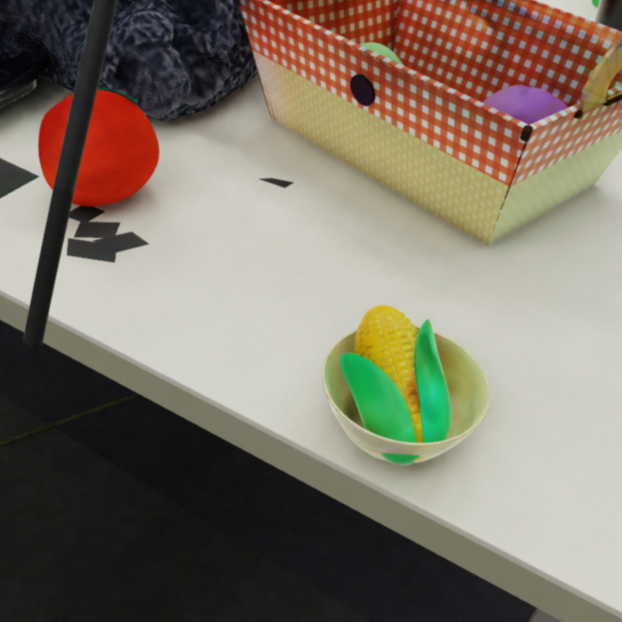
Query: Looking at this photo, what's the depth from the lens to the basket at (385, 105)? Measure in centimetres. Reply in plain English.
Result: The camera sees the basket at (385, 105) at a depth of 54 cm.
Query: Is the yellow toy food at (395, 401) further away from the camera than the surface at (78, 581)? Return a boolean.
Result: False
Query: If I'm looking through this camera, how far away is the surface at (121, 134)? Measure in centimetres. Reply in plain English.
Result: The camera's distance to the surface at (121, 134) comes out to 50 cm.
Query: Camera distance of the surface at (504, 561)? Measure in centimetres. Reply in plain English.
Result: The surface at (504, 561) appears at a camera distance of 36 cm.
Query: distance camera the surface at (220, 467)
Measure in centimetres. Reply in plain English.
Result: The surface at (220, 467) sits 134 cm from the camera.
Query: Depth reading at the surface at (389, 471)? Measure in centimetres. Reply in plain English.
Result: Seen from the camera, the surface at (389, 471) lies at a depth of 39 cm.
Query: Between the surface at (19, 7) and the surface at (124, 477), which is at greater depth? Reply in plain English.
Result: When the surface at (19, 7) and the surface at (124, 477) are compared by camera distance, the farther is the surface at (124, 477).
